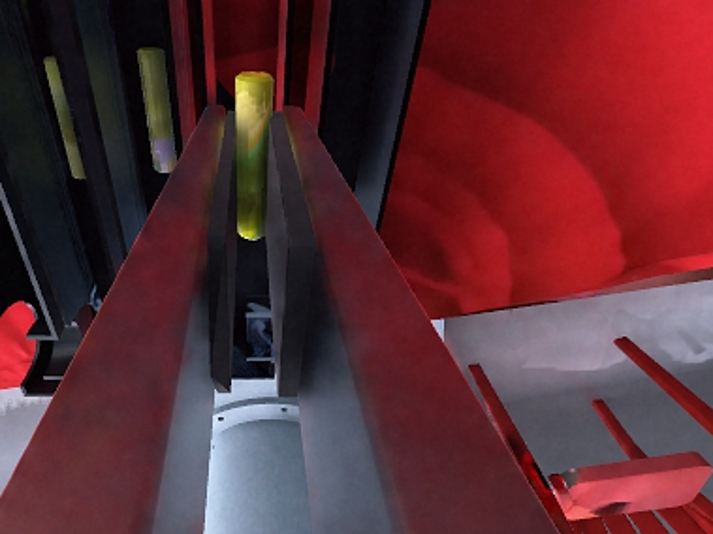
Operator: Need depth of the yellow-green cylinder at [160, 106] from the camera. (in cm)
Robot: Its depth is about 10.5 centimetres.
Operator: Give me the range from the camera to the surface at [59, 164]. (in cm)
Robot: Estimated at 11.1 centimetres.
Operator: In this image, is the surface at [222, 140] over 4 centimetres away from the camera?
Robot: yep
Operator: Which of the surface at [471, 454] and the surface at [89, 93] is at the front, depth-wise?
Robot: The surface at [471, 454] is in front.
